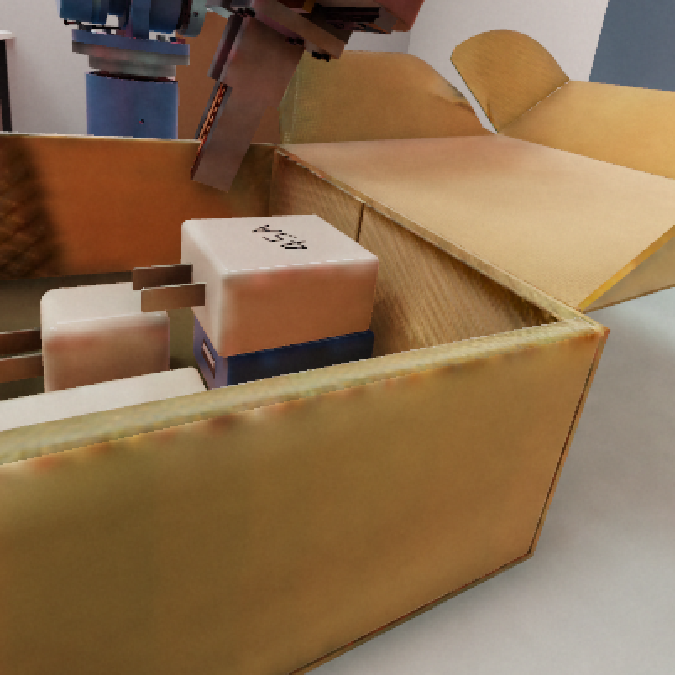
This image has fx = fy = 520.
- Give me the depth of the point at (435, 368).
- 0.076 m
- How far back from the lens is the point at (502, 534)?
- 0.110 m
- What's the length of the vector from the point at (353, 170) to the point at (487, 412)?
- 0.122 m
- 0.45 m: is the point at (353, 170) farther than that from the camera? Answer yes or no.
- no
